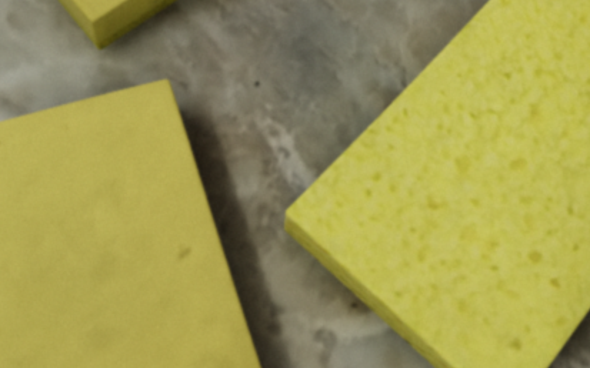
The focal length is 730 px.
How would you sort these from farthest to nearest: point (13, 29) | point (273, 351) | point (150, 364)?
point (13, 29), point (273, 351), point (150, 364)

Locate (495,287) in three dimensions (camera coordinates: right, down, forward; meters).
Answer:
(0.052, 0.027, 0.189)

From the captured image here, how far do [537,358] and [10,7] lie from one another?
182mm

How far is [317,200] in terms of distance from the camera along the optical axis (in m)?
0.193

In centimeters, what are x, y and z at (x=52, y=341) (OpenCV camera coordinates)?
(-5.6, 3.7, 17.0)

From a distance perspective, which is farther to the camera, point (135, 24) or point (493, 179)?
point (135, 24)

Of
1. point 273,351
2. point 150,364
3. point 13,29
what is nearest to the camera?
point 150,364

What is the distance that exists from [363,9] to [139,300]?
11.8cm

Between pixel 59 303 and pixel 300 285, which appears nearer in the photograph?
pixel 59 303

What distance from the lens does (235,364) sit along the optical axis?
172mm

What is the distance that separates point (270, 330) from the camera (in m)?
0.197

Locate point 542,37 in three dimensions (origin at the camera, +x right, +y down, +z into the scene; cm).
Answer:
(7.4, -4.4, 21.6)

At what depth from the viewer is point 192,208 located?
18.4 cm

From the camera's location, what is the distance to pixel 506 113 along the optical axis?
0.206 metres

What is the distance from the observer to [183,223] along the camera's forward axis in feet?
0.599

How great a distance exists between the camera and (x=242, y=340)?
17.4 cm

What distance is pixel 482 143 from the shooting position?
0.665 feet

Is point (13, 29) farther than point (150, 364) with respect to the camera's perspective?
Yes

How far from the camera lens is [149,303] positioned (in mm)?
175

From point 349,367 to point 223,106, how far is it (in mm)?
83

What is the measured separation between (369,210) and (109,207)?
2.64 inches

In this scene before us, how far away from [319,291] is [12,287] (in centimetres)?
7.9

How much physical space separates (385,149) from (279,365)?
65 mm
